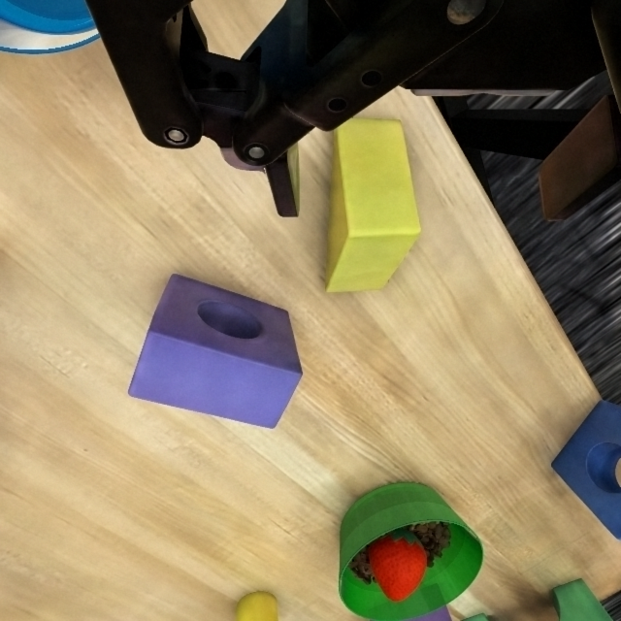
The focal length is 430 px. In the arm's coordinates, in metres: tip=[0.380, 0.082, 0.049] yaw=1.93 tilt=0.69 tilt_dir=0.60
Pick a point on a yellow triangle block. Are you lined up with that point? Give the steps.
Yellow triangle block: pixel (373, 179)
Spot straight below the gripper: (366, 186)
Gap right in the picture ≈ 0.004 m
Gap up in the picture ≈ 0.003 m
Picture right, in the arm's axes = (cos(yaw), sin(yaw)) = (cos(1.93), sin(1.93)) = (-0.352, 0.936)
Picture up, in the arm's axes = (-sin(yaw), cos(yaw)) = (-0.936, -0.352)
Move = gap right × picture right + gap up × picture up = 0.004 × (-0.352, 0.936) + 0.003 × (-0.936, -0.352) = (-0.004, 0.003) m
Goal = tip + move = (0.380, 0.082) + (-0.004, 0.003) = (0.376, 0.085) m
Distance to move = √((-0.004)² + 0.003²) = 0.005 m
Lined up (within 0.02 m)? 0.005 < 0.02, so yes
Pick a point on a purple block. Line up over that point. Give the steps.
Purple block: pixel (228, 333)
Spot straight below the gripper: (366, 186)
Gap right in the picture ≈ -0.076 m
Gap up in the picture ≈ -0.086 m
Picture right, in the arm's axes = (cos(yaw), sin(yaw)) = (cos(1.93), sin(1.93)) = (-0.352, 0.936)
Picture up, in the arm's axes = (-sin(yaw), cos(yaw)) = (-0.936, -0.352)
Move = gap right × picture right + gap up × picture up = -0.076 × (-0.352, 0.936) + (-0.086) × (-0.936, -0.352) = (0.107, -0.041) m
Goal = tip + move = (0.380, 0.082) + (0.107, -0.041) = (0.487, 0.041) m
Distance to move = √(0.107² + (-0.041)²) = 0.115 m
Lined up to begin with (within 0.02 m)? 0.115 ≥ 0.02, so no
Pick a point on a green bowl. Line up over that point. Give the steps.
Green bowl: pixel (430, 598)
Spot straight below the gripper: (366, 186)
Gap right in the picture ≈ 0.076 m
Gap up in the picture ≈ -0.347 m
Picture right, in the arm's axes = (cos(yaw), sin(yaw)) = (cos(1.93), sin(1.93)) = (-0.352, 0.936)
Picture up, in the arm's axes = (-sin(yaw), cos(yaw)) = (-0.936, -0.352)
Move = gap right × picture right + gap up × picture up = 0.076 × (-0.352, 0.936) + (-0.347) × (-0.936, -0.352) = (0.298, 0.193) m
Goal = tip + move = (0.380, 0.082) + (0.298, 0.193) = (0.678, 0.275) m
Distance to move = √(0.298² + 0.193²) = 0.355 m
Lined up to begin with (within 0.02 m)? 0.355 ≥ 0.02, so no
